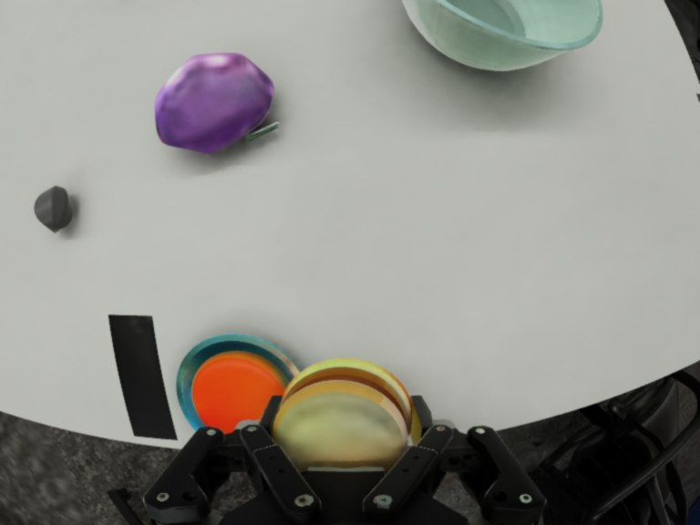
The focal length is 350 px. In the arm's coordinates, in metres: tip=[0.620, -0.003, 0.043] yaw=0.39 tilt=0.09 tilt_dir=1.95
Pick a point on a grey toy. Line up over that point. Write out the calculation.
Grey toy: at (56, 213)
Spot straight below the gripper: (346, 382)
Error right in the picture ~ -0.233 m
Error up in the picture ~ 0.125 m
Picture right, in the arm's axes = (cos(yaw), sin(yaw)) = (cos(0.39), sin(0.39)) = (0.925, 0.380)
Picture up, in the arm's axes = (-sin(yaw), cos(yaw)) = (-0.380, 0.925)
Move = error right * picture right + error up * picture up = -0.233 * (0.925, 0.380) + 0.125 * (-0.380, 0.925) = (-0.263, 0.027) m
New position = tip + move = (0.620, -0.003) + (-0.263, 0.027) = (0.357, 0.024) m
Distance to move = sqrt((-0.263)**2 + 0.027**2) = 0.264 m
Lined up before moving (within 0.02 m)? 0.264 >= 0.02, so no
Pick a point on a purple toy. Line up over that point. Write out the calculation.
Purple toy: at (235, 97)
Spot straight below the gripper: (346, 382)
Error right in the picture ~ -0.067 m
Error up in the picture ~ 0.184 m
Picture right, in the arm's axes = (cos(yaw), sin(yaw)) = (cos(0.39), sin(0.39)) = (0.925, 0.380)
Picture up, in the arm's axes = (-sin(yaw), cos(yaw)) = (-0.380, 0.925)
Move = error right * picture right + error up * picture up = -0.067 * (0.925, 0.380) + 0.184 * (-0.380, 0.925) = (-0.132, 0.145) m
New position = tip + move = (0.620, -0.003) + (-0.132, 0.145) = (0.488, 0.142) m
Distance to move = sqrt((-0.132)**2 + 0.145**2) = 0.196 m
Lined up before moving (within 0.02 m)? 0.196 >= 0.02, so no
